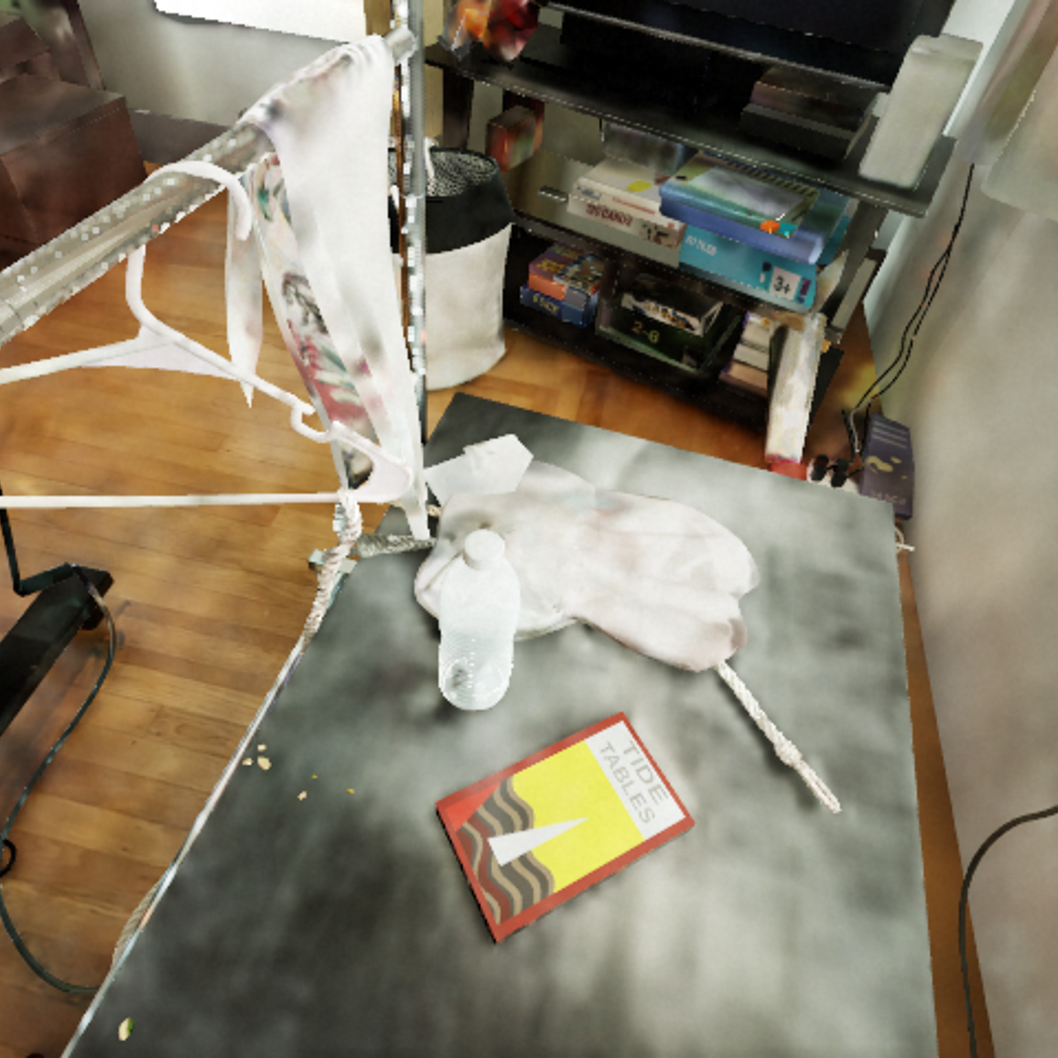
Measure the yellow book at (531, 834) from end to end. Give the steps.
Physical span: about 17.9 cm
Opposite edges: (463, 875), (654, 762)
Span in the image = sqrt((654 - 463)^2 + (875 - 762)^2) = 222 px
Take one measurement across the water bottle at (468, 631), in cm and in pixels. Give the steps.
Physical span: about 5.7 cm
Opposite edges: (441, 631), (515, 631)
Span in the image = 515 - 441 = 74 px
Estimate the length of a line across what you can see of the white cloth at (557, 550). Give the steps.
Physical span: about 31.8 cm
Opposite edges: (439, 516), (738, 604)
Span in the image = sqrt((738 - 439)^2 + (604 - 516)^2) = 312 px
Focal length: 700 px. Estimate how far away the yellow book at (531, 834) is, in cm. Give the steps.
Distance = focal length * physical span / span in the image = 700 * 17.9 / 222 = 56.4 cm
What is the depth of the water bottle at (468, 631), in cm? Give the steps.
Distance = focal length * physical span / span in the image = 700 * 5.7 / 74 = 53.9 cm
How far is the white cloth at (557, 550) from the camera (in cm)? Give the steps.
Distance = focal length * physical span / span in the image = 700 * 31.8 / 312 = 71.3 cm
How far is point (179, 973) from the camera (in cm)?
48.0
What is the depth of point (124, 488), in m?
1.344
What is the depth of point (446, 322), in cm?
150.3
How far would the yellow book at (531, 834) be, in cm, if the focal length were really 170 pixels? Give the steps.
Distance = focal length * physical span / span in the image = 170 * 17.9 / 222 = 13.7 cm
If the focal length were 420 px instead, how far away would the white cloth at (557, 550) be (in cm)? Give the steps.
Distance = focal length * physical span / span in the image = 420 * 31.8 / 312 = 42.8 cm
